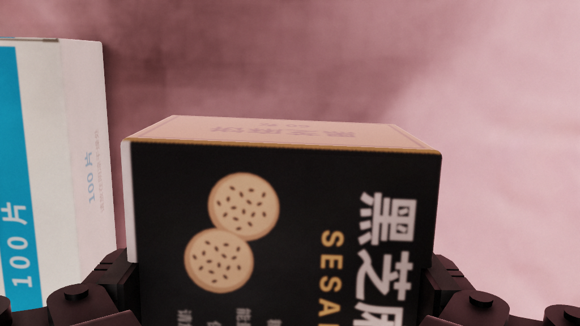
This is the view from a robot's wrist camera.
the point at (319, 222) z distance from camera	12.2 cm
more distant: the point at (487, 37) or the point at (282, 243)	the point at (487, 37)
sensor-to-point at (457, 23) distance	24.3 cm
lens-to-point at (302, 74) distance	24.7 cm
